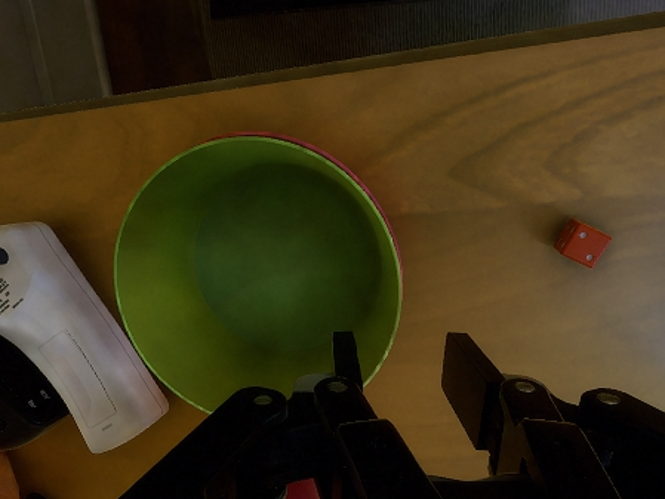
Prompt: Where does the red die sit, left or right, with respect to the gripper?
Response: right

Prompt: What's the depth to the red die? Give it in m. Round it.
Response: 0.21

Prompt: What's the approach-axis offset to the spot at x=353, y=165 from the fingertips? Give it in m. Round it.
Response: 0.08

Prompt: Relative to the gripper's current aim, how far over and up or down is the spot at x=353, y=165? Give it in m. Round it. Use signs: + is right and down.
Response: -0.01, -0.06

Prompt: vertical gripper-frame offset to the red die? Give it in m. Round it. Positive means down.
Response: -0.03

